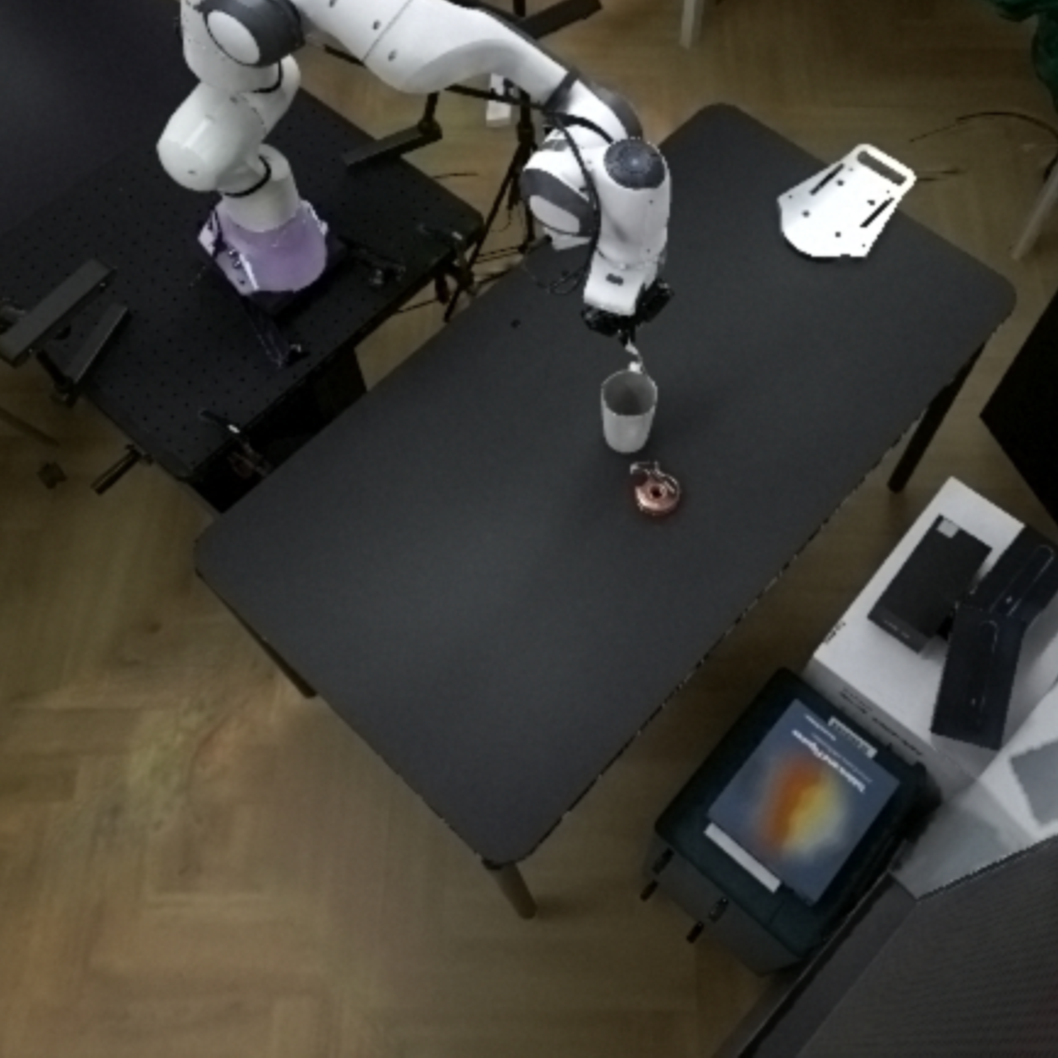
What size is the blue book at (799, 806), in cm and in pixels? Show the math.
True span ≈ 24.0 cm
Endpoints: (757, 861), (850, 743)
Span in pixels = √((850 - 757)² + (861 - 743)²) = 150 px
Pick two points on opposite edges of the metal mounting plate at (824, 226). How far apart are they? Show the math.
True span ≈ 16.8 cm
Endpoints: (805, 181), (882, 231)
Span in pixels = √((882 - 805)² + (231 - 181)²) = 92 px
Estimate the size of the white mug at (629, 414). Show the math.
True span ≈ 13.4 cm
Endpoints: (629, 368), (629, 451)
Span in pixels = 451 - 368 = 83 px
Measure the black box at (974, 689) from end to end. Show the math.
True span ≈ 20.1 cm
Endpoints: (964, 742), (990, 611)
Span in pixels = √((990 - 964)² + (742 - 611)²) = 134 px
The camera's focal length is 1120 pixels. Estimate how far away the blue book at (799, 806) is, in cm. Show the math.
Depth = focal length × true span / span in pixels = 1120 × 24.0 / 150 = 179.2 cm
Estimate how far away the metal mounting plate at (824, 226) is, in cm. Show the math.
Depth = focal length × true span / span in pixels = 1120 × 16.8 / 92 = 204.5 cm
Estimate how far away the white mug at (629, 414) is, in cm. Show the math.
Depth = focal length × true span / span in pixels = 1120 × 13.4 / 83 = 180.8 cm
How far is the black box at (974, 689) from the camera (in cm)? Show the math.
Depth = focal length × true span / span in pixels = 1120 × 20.1 / 134 = 168.0 cm
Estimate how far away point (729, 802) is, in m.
1.745
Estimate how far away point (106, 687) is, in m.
2.364
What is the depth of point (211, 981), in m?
2.094
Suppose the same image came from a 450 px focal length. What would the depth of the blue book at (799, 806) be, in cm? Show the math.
Depth = focal length × true span / span in pixels = 450 × 24.0 / 150 = 72.0 cm
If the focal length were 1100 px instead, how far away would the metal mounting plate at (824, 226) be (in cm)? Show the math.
Depth = focal length × true span / span in pixels = 1100 × 16.8 / 92 = 200.9 cm
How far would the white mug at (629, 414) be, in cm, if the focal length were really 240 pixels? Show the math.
Depth = focal length × true span / span in pixels = 240 × 13.4 / 83 = 38.7 cm
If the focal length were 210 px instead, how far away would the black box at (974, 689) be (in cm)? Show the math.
Depth = focal length × true span / span in pixels = 210 × 20.1 / 134 = 31.5 cm
